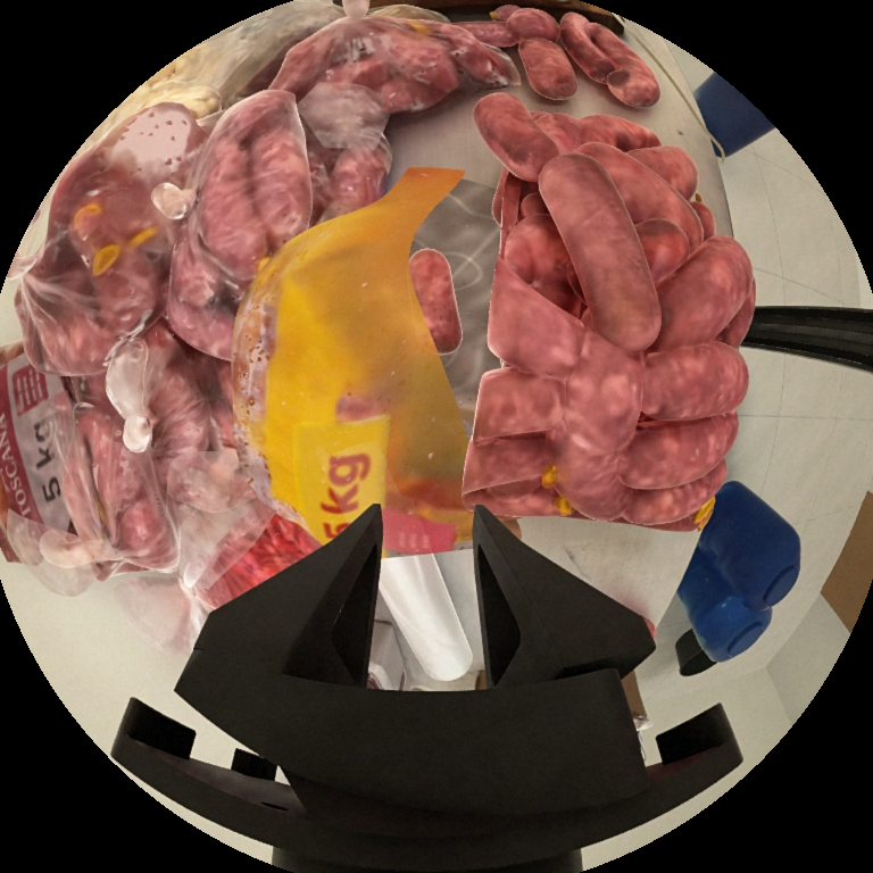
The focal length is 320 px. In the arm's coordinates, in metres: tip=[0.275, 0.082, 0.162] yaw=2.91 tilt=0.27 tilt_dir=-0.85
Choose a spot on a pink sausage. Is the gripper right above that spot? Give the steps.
Pink sausage: at (625, 299)
Going straight down, the gripper lands at: (461, 438)
Gap right in the picture ≈ 0.079 m
Gap up in the picture ≈ 0.087 m
Picture right, in the arm's axes = (cos(yaw), sin(yaw)) = (cos(2.91), sin(2.91)) = (-0.973, 0.230)
Picture up, in the arm's axes = (-sin(yaw), cos(yaw)) = (-0.230, -0.973)
Move = gap right × picture right + gap up × picture up = 0.079 × (-0.973, 0.230) + 0.087 × (-0.230, -0.973) = (-0.097, -0.066) m
New position = tip + move = (0.275, 0.082) + (-0.097, -0.066) = (0.178, 0.016) m
Length of the move = √((-0.097)² + (-0.066)²) = 0.117 m
Lined up (within 0.02 m)? 0.117 ≥ 0.02, so no
